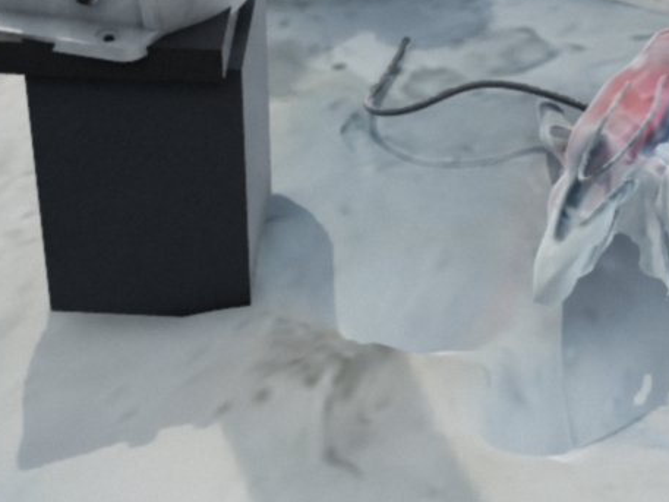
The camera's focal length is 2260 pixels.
**From the camera, how far is the dark cord at x=375, y=90? Spell it out.**
one hundred seventy-two centimetres

**depth from camera for the spot at pixel x=388, y=111
Spell it out.**
one hundred sixty-six centimetres

**Let me know the depth of the spot at pixel x=596, y=100. Spell it out.**
one hundred sixty centimetres

**What distance separates the spot at pixel x=558, y=185 from the camera? Spell it out.**
one hundred fifty-seven centimetres

**Looking at this photo, what's the depth of the spot at pixel x=372, y=113? Spell it out.**
one hundred sixty-seven centimetres

**Tell me how far it is between the dark cord at x=375, y=90 and the spot at pixel x=372, y=113. Spell it out.**
five centimetres

